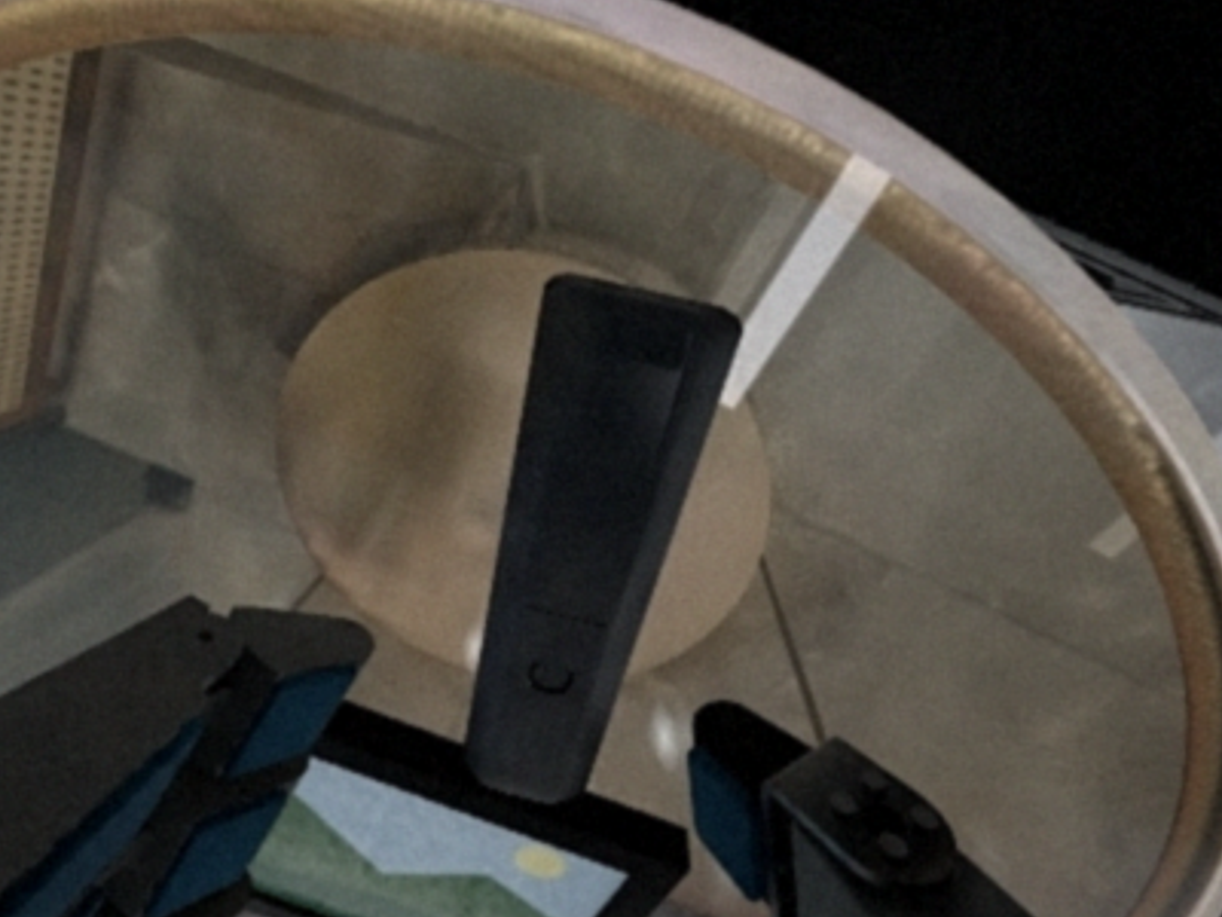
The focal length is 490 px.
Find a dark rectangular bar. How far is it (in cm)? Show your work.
Position in the image: (572, 652)
Opposite edges: (501, 524), (665, 561)
Apparent size = sqrt((665 - 501)**2 + (561 - 524)**2) = 168 px
Physical size ~ 4.4 cm
Depth = focal length * physical size / apparent size = 490 * 4.4 / 168 = 12.8 cm
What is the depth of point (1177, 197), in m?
0.172
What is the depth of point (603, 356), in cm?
9.7
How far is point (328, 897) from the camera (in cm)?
22.3
